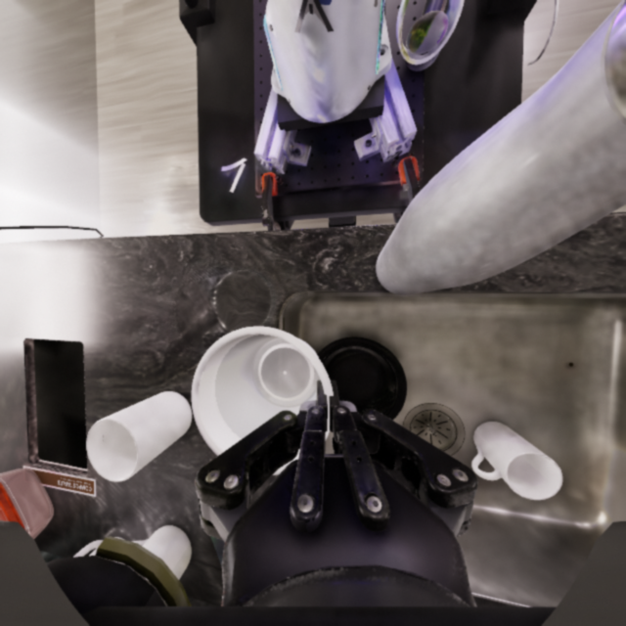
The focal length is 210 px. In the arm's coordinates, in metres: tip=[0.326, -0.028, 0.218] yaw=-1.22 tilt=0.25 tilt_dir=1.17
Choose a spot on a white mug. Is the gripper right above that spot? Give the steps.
White mug: pixel (147, 437)
Going straight down, the gripper lands at: (339, 345)
Gap right in the image: about -0.222 m
Gap up in the image: about -0.088 m
Image right, in the arm's axes = (cos(yaw), sin(yaw)) = (cos(-1.22), sin(-1.22)) = (0.344, -0.939)
Image up, in the arm's axes = (-sin(yaw), cos(yaw)) = (0.939, 0.344)
Move = gap right * image right + gap up * image up = -0.222 * (0.344, -0.939) + (-0.088) * (0.939, 0.344) = (-0.159, 0.178) m
Target = tip + move = (0.326, -0.028) + (-0.159, 0.178) = (0.167, 0.150) m
Length of the move = sqrt((-0.159)^2 + 0.178^2) = 0.239 m
Lined up (within 0.02 m)? 0.239 >= 0.02, so no
